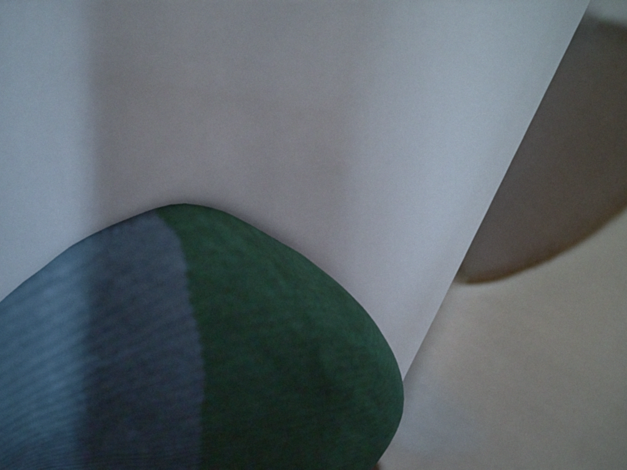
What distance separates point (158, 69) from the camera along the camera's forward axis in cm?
6.9

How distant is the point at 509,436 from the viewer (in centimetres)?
23.4

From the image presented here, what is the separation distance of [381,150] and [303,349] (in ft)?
0.127

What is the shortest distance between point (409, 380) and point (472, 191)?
0.431ft

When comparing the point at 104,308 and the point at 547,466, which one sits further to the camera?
the point at 547,466

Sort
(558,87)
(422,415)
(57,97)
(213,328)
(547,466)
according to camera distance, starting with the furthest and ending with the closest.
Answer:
(422,415) > (547,466) > (558,87) > (213,328) > (57,97)

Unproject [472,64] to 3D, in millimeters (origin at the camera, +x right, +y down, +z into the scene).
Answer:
(28, -30, 115)

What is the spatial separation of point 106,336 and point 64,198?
0.73 inches

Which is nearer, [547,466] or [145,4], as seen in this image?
[145,4]

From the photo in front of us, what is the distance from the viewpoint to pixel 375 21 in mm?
90

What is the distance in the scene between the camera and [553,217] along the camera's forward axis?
200 mm

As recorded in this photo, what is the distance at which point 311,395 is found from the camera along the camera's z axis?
94mm

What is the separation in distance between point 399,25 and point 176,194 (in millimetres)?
41

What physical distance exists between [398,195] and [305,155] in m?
0.033

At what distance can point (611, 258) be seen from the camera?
0.625 ft

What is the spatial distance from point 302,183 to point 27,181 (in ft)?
0.145

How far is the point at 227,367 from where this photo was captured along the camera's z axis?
0.087 metres

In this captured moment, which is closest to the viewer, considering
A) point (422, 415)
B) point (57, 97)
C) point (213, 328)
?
point (57, 97)

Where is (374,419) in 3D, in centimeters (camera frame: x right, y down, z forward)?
(1.0, 3.0, 10.5)

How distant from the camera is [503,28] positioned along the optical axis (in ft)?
0.380

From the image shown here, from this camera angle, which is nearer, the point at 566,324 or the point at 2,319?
the point at 2,319

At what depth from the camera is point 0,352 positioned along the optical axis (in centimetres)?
7.4

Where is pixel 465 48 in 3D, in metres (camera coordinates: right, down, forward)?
(0.026, -0.032, 0.111)
